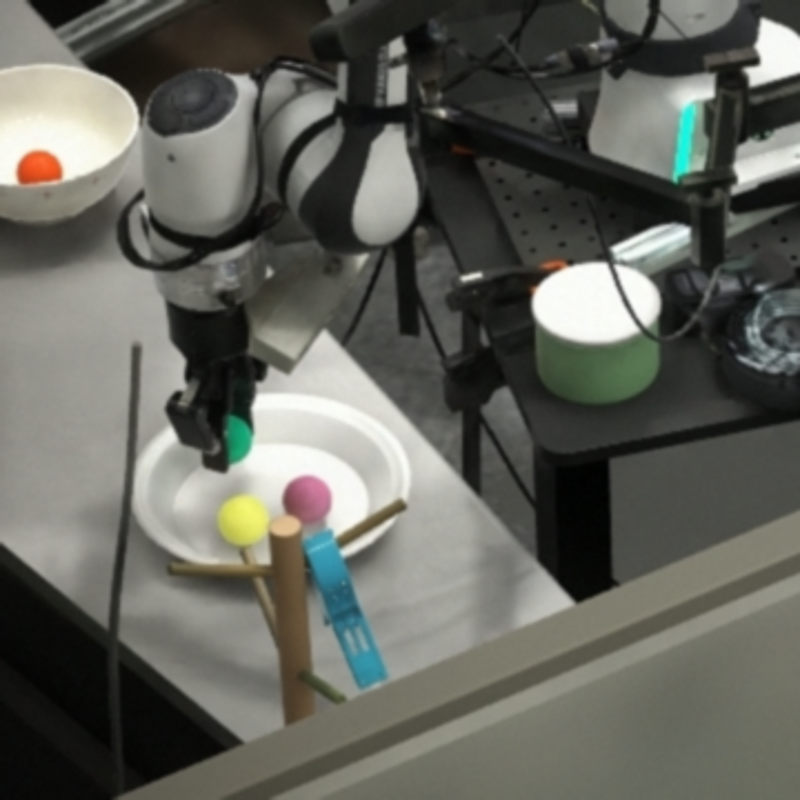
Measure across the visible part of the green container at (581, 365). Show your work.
Real size ≈ 9.7 cm
Opposite edges: (538, 362), (657, 372)
Apparent size = √((657 − 538)² + (372 − 362)²) = 119 px
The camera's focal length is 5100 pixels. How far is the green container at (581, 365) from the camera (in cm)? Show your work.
Depth = focal length × real size / apparent size = 5100 × 9.7 / 119 = 415.7 cm
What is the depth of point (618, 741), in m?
2.68
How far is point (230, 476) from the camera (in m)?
4.12
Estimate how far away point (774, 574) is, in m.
2.70
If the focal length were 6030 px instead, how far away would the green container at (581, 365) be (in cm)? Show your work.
Depth = focal length × real size / apparent size = 6030 × 9.7 / 119 = 491.5 cm
